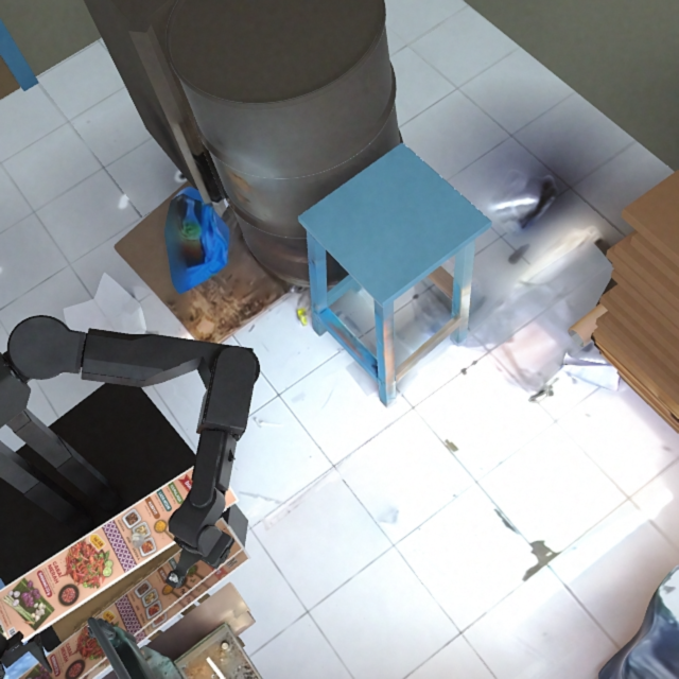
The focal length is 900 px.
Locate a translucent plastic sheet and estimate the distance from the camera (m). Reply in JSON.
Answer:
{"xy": [522, 350], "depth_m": 2.780}

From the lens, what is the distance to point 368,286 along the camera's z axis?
2301 mm

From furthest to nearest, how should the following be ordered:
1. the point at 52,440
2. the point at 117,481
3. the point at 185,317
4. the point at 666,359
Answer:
the point at 185,317 → the point at 117,481 → the point at 666,359 → the point at 52,440

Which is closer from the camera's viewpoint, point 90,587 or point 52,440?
point 90,587

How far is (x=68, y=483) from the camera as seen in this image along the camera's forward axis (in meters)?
2.532

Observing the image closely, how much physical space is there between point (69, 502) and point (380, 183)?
46.21 inches

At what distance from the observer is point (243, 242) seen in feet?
10.246

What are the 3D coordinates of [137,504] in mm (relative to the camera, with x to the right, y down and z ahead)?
(-455, 371, 2031)

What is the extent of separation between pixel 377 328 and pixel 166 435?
67.5cm

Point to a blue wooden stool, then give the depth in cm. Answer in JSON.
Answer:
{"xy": [406, 197], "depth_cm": 241.3}

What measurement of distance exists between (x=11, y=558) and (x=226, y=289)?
109.4 centimetres

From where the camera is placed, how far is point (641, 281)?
6.879 feet

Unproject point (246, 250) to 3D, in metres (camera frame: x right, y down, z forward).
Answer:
(-0.319, -0.305, 3.105)

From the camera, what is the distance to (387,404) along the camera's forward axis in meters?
2.749

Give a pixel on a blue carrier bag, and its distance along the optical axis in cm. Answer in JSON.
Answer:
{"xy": [196, 258], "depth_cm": 305.7}

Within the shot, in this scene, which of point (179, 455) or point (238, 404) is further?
point (179, 455)

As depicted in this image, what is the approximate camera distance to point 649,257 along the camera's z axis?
2033 millimetres

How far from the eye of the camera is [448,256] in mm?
2316

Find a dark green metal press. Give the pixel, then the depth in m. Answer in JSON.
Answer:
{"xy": [123, 651], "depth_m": 1.687}

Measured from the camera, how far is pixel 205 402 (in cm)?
173.1

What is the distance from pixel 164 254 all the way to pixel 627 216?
66.49 inches
